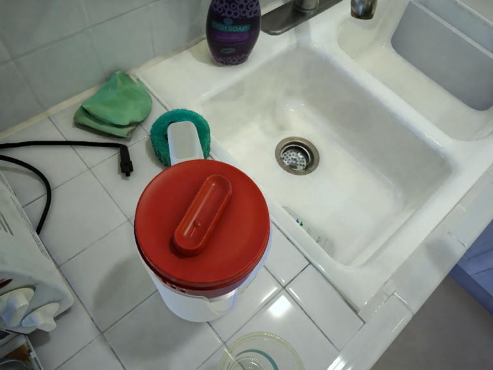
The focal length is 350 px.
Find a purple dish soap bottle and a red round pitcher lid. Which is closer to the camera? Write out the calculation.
Purple dish soap bottle: pixel (231, 47), depth ≈ 64.8 cm
Red round pitcher lid: pixel (183, 241), depth ≈ 28.3 cm
Compare the depths: 28.3 < 64.8
Closer to the camera: red round pitcher lid
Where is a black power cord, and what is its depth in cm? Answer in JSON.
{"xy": [124, 154], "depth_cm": 55.0}
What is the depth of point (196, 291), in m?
0.304
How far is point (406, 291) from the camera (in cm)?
52.5
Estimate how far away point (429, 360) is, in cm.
136.0
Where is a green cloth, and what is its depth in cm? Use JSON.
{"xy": [105, 106], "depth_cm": 58.2}
